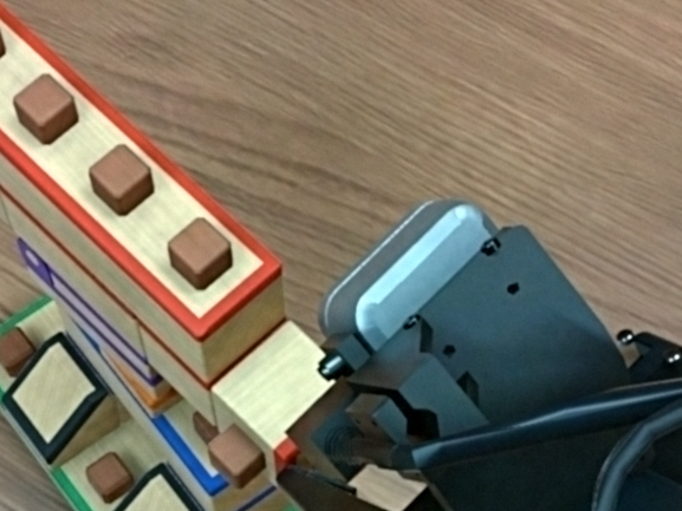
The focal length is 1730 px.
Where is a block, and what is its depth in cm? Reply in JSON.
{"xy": [85, 407], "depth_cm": 61.6}
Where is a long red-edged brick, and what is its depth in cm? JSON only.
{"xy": [2, 106], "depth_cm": 49.0}
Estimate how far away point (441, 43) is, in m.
0.717
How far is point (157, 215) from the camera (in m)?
0.475
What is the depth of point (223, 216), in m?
0.474
